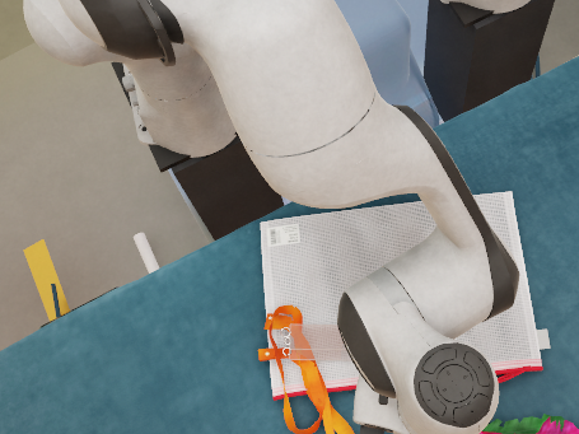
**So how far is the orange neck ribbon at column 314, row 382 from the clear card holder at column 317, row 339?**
The straight-line distance between the orange neck ribbon at column 314, row 382 and the clear card holder at column 317, row 339 is 5.6 centimeters.

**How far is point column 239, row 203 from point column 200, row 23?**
Between point column 239, row 203 and point column 200, row 23, the distance is 82.3 centimeters.

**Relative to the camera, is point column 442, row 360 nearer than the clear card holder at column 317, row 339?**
Yep

